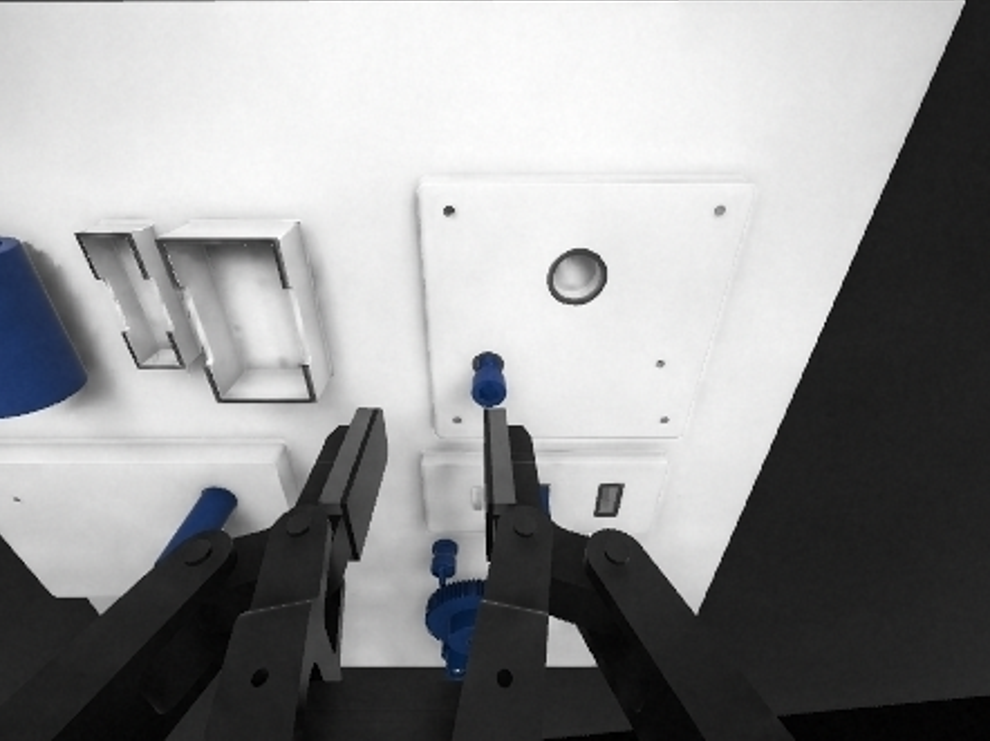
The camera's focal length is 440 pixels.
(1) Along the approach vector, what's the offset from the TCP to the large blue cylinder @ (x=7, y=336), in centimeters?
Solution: The large blue cylinder @ (x=7, y=336) is 3 centimeters ahead.
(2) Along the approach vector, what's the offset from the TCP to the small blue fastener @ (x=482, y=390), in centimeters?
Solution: The small blue fastener @ (x=482, y=390) is 3 centimeters ahead.
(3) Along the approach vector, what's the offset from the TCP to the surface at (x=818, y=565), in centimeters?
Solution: The surface at (x=818, y=565) is 6 centimeters ahead.
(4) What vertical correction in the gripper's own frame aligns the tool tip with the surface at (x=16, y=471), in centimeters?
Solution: The up/down offset of the surface at (x=16, y=471) from the tool axis, in gripper coordinates, is 6 centimeters down.
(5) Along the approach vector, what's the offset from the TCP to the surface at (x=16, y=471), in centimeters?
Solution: The surface at (x=16, y=471) is 4 centimeters ahead.
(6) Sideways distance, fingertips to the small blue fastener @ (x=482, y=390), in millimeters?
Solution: About 15 millimeters to the right.
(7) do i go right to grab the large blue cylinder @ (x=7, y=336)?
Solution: Nope
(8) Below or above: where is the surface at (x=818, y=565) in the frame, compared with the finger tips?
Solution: In the frame, the surface at (x=818, y=565) is below the finger tips.
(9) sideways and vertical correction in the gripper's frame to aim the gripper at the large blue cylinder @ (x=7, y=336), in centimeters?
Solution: Aligning the claw with the large blue cylinder @ (x=7, y=336) in gripper coordinates takes 15 centimeters to the left and 2 centimeters up.
